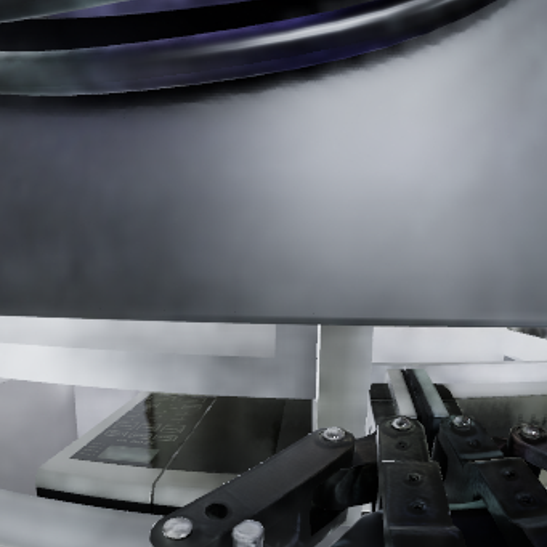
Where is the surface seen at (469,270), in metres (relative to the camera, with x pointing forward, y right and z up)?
(0.065, 0.028, 0.001)

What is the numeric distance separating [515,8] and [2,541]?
18.9 centimetres

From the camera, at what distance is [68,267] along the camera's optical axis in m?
0.071

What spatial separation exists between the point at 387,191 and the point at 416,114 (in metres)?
0.013

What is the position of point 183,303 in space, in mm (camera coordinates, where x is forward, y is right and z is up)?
(69, -13, -4)

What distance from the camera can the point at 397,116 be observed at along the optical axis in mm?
66

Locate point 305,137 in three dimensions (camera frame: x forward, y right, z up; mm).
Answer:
(67, 5, 20)

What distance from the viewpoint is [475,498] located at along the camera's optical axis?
90 mm

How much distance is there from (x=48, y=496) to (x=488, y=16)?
337 mm

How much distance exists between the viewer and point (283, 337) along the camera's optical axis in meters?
0.181

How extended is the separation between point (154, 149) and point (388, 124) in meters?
0.035

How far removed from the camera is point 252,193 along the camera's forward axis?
68mm

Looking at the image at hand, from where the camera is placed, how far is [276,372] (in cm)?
18.1

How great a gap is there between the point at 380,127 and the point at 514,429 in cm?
8.9

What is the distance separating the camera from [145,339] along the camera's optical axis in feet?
0.716

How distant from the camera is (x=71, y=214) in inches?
2.78

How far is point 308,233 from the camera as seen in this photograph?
6.7cm
